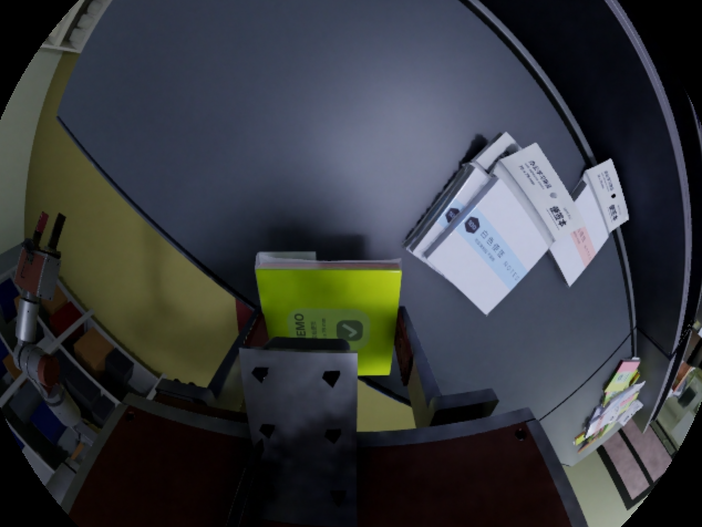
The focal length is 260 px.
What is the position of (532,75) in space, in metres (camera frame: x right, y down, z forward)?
(0.161, -0.167, 0.149)

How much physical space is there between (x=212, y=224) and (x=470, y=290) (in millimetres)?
213

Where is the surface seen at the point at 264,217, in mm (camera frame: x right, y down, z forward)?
(-68, -36, 193)

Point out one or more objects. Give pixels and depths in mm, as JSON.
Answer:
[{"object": "white note packet", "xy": [502, 220], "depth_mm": 160}, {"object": "pink green yellow note packet", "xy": [621, 376], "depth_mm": 285}]

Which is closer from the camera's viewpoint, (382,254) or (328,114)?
(328,114)

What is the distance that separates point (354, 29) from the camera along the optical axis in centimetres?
13.6

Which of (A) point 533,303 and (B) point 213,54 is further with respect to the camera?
(A) point 533,303

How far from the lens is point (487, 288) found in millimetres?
181

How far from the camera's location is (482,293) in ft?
0.599

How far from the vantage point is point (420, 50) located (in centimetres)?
14.2

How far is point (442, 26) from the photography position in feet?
0.431

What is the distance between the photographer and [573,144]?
0.530ft

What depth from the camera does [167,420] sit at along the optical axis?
0.199 ft

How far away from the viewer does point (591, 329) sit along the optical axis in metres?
0.248

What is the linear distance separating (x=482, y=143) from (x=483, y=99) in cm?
3.7

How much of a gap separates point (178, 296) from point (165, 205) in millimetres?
1767

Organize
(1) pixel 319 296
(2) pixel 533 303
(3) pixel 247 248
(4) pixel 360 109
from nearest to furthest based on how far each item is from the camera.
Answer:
(1) pixel 319 296
(4) pixel 360 109
(3) pixel 247 248
(2) pixel 533 303

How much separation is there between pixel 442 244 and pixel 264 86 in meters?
0.172
